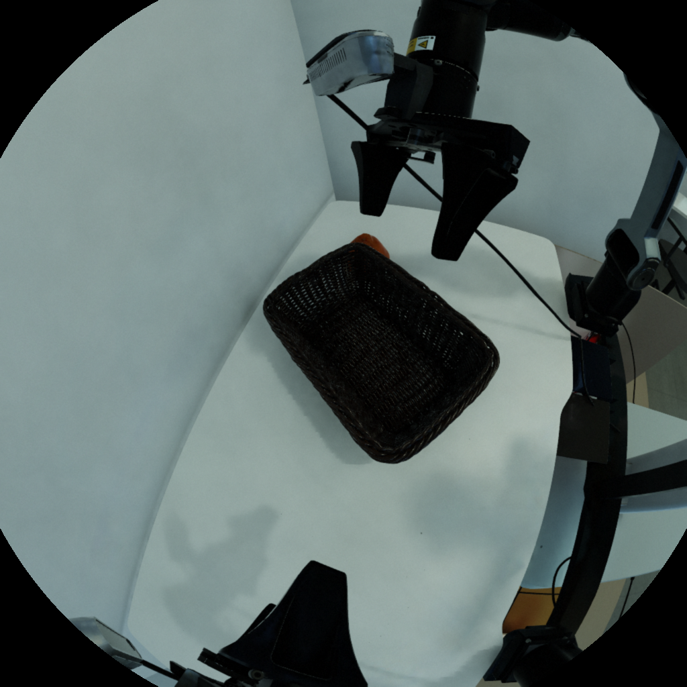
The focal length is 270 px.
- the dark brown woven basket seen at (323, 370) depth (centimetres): 34.5
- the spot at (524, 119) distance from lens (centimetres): 32.7
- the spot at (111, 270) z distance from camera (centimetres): 22.9
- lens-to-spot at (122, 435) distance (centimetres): 28.0
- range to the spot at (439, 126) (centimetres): 11.8
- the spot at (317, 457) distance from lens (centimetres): 35.6
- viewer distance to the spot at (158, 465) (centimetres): 35.0
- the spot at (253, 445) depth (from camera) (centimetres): 37.8
